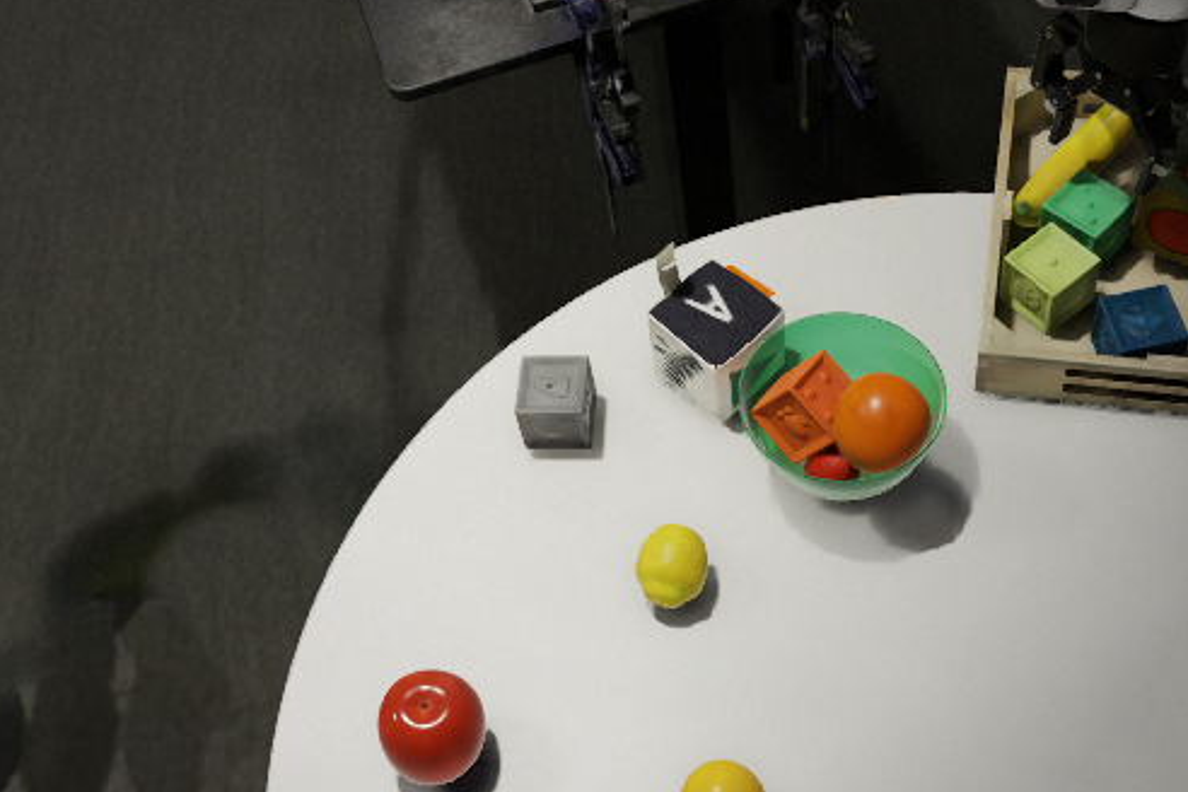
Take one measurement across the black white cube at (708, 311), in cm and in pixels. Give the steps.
True span ~ 10.5 cm
Endpoints: (671, 381), (733, 266)
Apparent span = sqrt((733 - 671)**2 + (381 - 266)**2) = 131 px
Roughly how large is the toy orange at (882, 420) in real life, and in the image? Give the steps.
True span ~ 7.0 cm
Endpoints: (845, 458), (915, 388)
Apparent span = sqrt((915 - 845)**2 + (458 - 388)**2) = 99 px
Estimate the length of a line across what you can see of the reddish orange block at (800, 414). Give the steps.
True span ~ 7.4 cm
Endpoints: (773, 439), (847, 374)
Apparent span = sqrt((847 - 773)**2 + (439 - 374)**2) = 98 px
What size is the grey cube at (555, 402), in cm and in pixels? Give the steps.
True span ~ 7.6 cm
Endpoints: (555, 354), (555, 449)
Apparent span = 449 - 354 = 95 px
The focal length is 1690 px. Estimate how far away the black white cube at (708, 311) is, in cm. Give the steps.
Depth = focal length * true span / apparent span = 1690 * 10.5 / 131 = 135.5 cm
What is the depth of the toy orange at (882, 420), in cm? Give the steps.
Depth = focal length * true span / apparent span = 1690 * 7.0 / 99 = 119.5 cm
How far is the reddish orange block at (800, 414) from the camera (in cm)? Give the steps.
Depth = focal length * true span / apparent span = 1690 * 7.4 / 98 = 127.6 cm
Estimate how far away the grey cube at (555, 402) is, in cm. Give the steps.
Depth = focal length * true span / apparent span = 1690 * 7.6 / 95 = 135.2 cm
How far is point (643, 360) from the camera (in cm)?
138.3
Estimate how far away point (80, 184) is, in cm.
261.8
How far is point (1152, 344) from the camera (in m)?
1.266
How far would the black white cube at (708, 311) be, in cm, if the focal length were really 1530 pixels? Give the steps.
Depth = focal length * true span / apparent span = 1530 * 10.5 / 131 = 122.6 cm
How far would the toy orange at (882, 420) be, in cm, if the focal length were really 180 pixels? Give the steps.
Depth = focal length * true span / apparent span = 180 * 7.0 / 99 = 12.7 cm
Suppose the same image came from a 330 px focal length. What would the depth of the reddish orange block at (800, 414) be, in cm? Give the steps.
Depth = focal length * true span / apparent span = 330 * 7.4 / 98 = 24.9 cm
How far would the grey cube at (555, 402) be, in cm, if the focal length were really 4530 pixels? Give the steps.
Depth = focal length * true span / apparent span = 4530 * 7.6 / 95 = 362.4 cm
